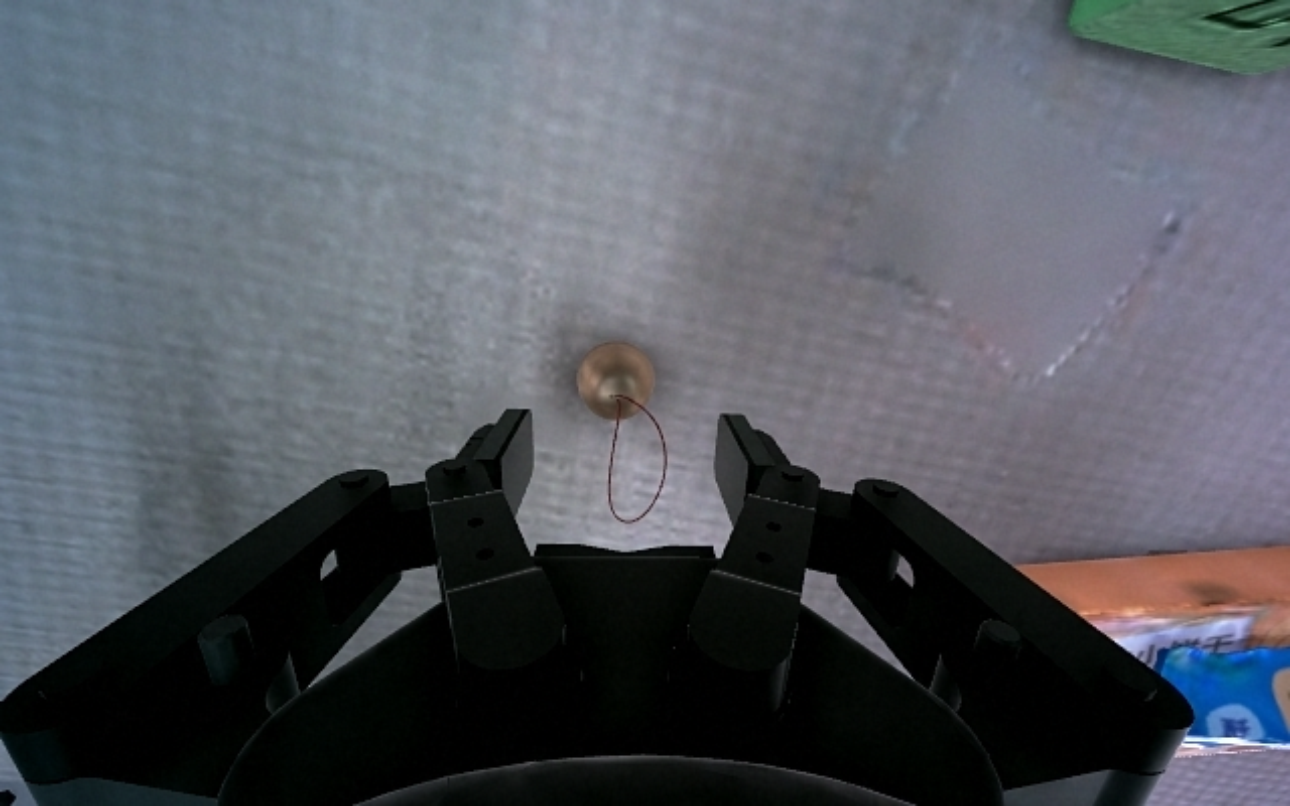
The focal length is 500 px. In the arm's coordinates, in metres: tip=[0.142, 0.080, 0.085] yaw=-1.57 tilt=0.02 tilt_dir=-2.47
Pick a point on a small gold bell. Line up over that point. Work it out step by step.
Small gold bell: at (623, 391)
Spot straight below the gripper: (624, 403)
Error right in the image: about 0.000 m
Error up in the image: about 0.005 m
Image right, in the arm's axes = (cos(yaw), sin(yaw)) = (cos(-1.57), sin(-1.57)) = (0.001, -1.000)
Image up, in the arm's axes = (-sin(yaw), cos(yaw)) = (1.000, 0.001)
Move = error right * image right + error up * image up = 0.000 * (0.001, -1.000) + 0.005 * (1.000, 0.001) = (0.005, 0.000) m
New position = tip + move = (0.142, 0.080) + (0.005, 0.000) = (0.147, 0.080) m
Length of the move = sqrt(0.005^2 + 0.000^2) = 0.005 m
Already lined up (within 0.02 m)? 0.005 < 0.02, so yes
